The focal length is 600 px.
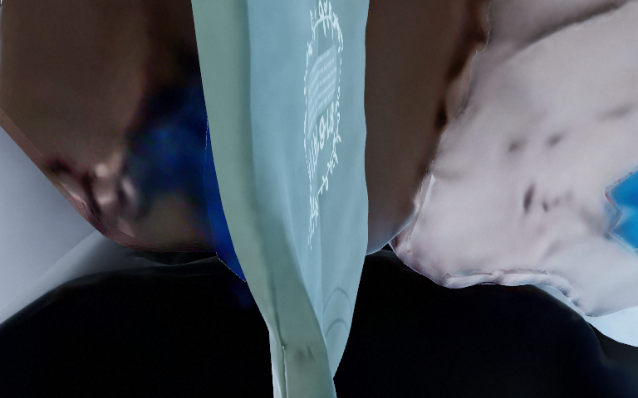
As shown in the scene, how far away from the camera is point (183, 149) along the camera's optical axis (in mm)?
357

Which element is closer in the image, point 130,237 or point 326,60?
point 326,60

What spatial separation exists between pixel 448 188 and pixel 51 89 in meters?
0.31

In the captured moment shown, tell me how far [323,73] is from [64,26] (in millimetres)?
164

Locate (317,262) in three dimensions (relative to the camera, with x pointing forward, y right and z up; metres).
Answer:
(0.240, -0.001, -0.025)

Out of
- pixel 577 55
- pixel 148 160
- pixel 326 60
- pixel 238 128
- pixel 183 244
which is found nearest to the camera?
pixel 238 128

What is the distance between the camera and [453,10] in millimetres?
435

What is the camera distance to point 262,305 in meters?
0.10

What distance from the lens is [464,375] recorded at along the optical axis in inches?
21.81

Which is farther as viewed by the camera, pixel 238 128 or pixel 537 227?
pixel 537 227

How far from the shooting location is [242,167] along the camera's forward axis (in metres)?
0.09

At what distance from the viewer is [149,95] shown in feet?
1.13

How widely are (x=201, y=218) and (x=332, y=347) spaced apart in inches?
5.26

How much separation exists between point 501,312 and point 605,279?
10.5cm

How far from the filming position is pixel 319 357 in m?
0.10

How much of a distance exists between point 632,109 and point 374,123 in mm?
213

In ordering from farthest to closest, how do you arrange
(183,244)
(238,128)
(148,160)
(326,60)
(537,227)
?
1. (537,227)
2. (183,244)
3. (148,160)
4. (326,60)
5. (238,128)

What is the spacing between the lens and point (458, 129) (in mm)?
476

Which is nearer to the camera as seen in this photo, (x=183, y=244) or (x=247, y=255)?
(x=247, y=255)

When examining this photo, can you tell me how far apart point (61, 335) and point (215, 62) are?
434mm

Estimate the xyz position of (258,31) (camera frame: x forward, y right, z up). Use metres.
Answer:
(0.097, -0.010, 0.027)

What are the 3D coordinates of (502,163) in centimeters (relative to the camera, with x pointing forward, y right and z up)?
(46.9, 14.3, 2.8)

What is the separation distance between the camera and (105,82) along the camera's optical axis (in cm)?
33.3
